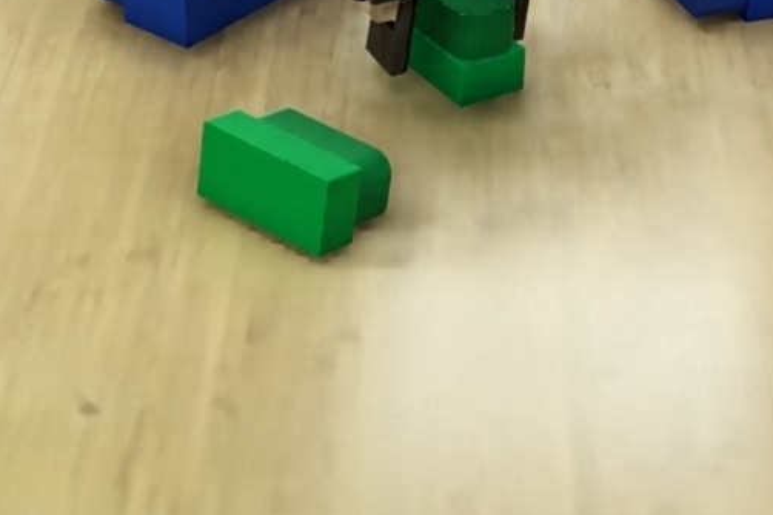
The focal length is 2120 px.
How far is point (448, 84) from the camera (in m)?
0.869
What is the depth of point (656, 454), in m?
0.682
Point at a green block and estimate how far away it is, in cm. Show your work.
Pixel: (279, 168)
Edges: (203, 131), (375, 217)
Size in the image = √((375 − 203)² + (217 − 131)²) = 192 px
Real size ≈ 7.2 cm
Depth = focal length × real size ÷ size in the image = 2120 × 7.2 ÷ 192 = 79.5 cm
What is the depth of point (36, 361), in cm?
73.2
